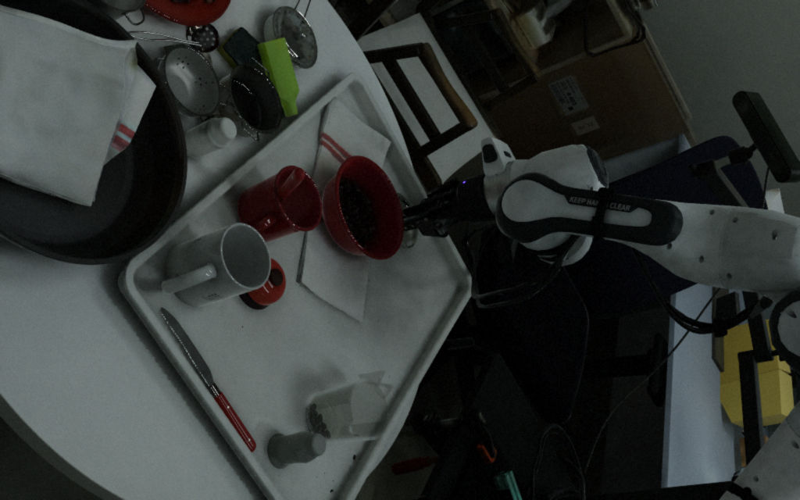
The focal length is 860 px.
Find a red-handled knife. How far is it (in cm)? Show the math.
Position in the image: (199, 365)
Opposite edges: (165, 309), (253, 451)
Span in pixels = √((253 − 165)² + (451 − 309)²) = 167 px
Physical span ≈ 20.5 cm
Depth = focal length × physical span / span in pixels = 860 × 20.5 / 167 = 105.6 cm
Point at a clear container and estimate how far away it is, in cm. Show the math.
Position in the image: (329, 416)
Opposite edges: (307, 409), (387, 404)
Span in pixels = √((387 − 307)² + (409 − 404)²) = 80 px
Physical span ≈ 10.8 cm
Depth = focal length × physical span / span in pixels = 860 × 10.8 / 80 = 116.1 cm
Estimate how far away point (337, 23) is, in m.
1.487
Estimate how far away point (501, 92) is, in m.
2.506
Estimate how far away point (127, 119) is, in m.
0.949
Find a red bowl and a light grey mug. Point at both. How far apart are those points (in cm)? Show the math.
Red bowl: at (376, 191), depth ≈ 137.7 cm
Light grey mug: at (197, 278), depth ≈ 96.7 cm
Difference in the image plane ≈ 22.7 cm
Depth difference = 137.7 − 96.7 = 41.0 cm
Total distance = √(difference in the image plane² + depth difference²) = √(22.7² + 41.0²) = 46.9 cm
